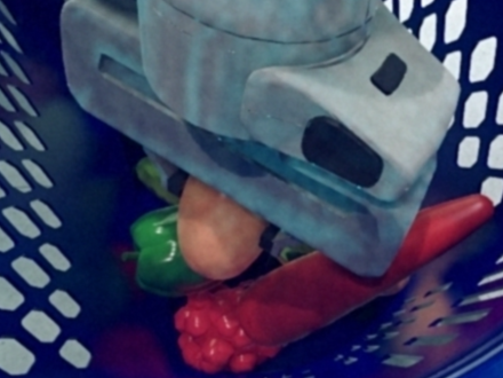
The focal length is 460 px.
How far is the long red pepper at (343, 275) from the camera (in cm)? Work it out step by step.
Real span ≈ 18.3 cm
Endpoints: (240, 327), (492, 201)
Span in the image = sqrt((492 - 240)^2 + (327 - 201)^2) = 282 px
Depth = focal length * real span / span in the image = 460 * 18.3 / 282 = 29.9 cm
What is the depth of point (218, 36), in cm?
14.2
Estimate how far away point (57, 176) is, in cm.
30.7
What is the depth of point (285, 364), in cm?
41.8
